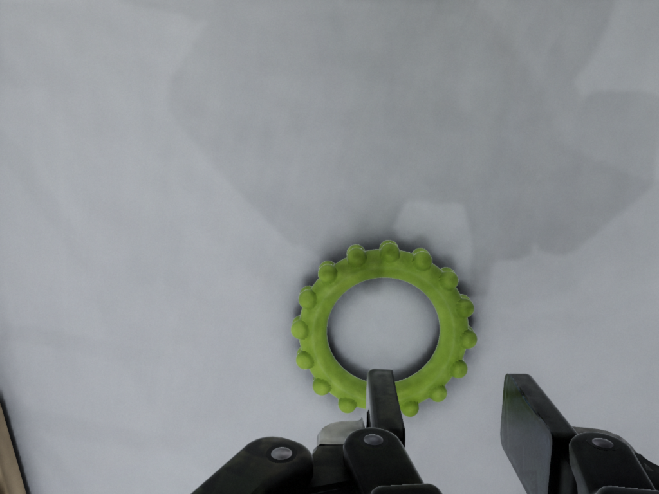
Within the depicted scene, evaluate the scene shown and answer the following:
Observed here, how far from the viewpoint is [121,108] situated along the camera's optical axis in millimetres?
208

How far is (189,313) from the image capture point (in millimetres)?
224

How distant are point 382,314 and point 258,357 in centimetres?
5.1

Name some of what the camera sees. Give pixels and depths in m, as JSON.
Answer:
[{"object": "green ring", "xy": [463, 339], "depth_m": 0.211}]

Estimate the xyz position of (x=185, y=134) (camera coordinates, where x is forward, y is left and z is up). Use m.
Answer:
(0.210, 0.052, 0.041)

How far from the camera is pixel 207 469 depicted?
0.779 ft

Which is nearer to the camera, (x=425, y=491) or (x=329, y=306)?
(x=425, y=491)

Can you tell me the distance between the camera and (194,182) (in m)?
0.213

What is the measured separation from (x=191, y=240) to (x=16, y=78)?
83 millimetres

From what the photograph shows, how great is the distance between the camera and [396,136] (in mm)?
209

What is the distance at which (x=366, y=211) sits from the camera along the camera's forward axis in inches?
8.44

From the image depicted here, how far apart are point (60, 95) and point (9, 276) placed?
0.234 ft

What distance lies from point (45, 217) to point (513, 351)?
183 mm

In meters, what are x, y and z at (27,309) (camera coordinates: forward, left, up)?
(0.225, 0.116, -0.024)

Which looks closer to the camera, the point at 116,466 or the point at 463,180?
the point at 463,180

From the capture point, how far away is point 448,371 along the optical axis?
0.215 m

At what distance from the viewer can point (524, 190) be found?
212mm

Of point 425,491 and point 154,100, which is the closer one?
point 425,491
